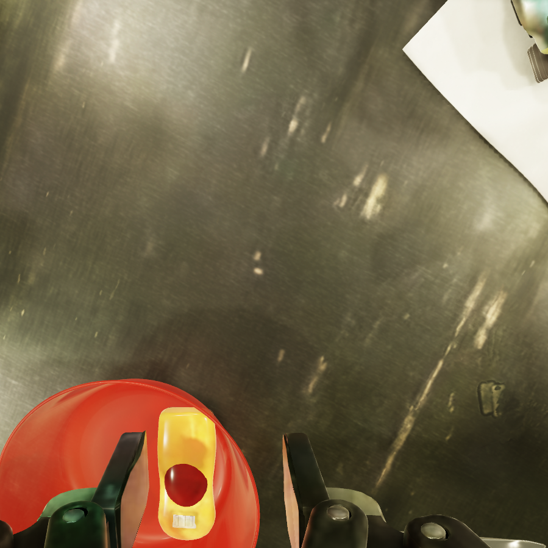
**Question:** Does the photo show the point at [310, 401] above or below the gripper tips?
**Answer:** Above

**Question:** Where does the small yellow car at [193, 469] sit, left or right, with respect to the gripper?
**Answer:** Left

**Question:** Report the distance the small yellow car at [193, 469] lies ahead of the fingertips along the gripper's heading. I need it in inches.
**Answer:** 3.5 in

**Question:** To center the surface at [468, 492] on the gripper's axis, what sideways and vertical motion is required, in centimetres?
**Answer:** Right by 12.6 cm, then down by 7.4 cm

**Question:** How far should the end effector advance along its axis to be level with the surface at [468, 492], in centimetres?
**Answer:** 9.6 cm

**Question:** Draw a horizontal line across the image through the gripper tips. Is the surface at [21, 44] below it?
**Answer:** No

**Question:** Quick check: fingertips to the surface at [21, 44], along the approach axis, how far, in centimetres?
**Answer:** 12.3 cm

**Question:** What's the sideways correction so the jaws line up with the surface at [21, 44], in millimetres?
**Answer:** Left by 95 mm

